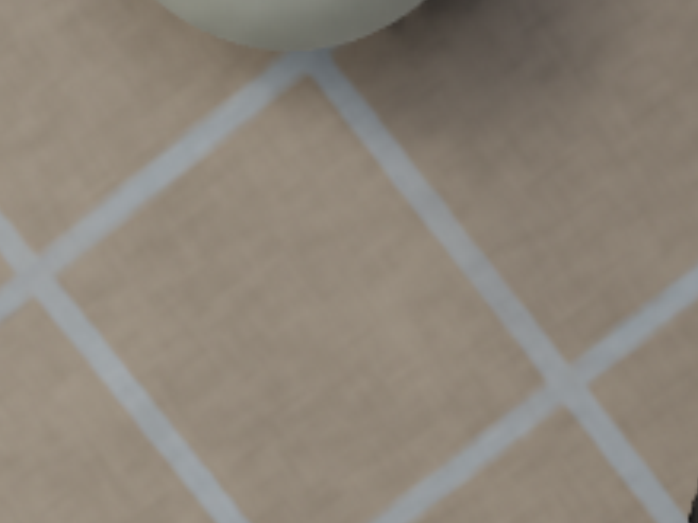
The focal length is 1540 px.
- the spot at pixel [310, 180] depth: 173 mm
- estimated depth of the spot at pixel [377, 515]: 176 mm
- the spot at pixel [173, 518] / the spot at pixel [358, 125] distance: 50 mm
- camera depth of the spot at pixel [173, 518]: 176 mm
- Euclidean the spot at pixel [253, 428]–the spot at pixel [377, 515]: 17 mm
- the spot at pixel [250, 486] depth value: 176 mm
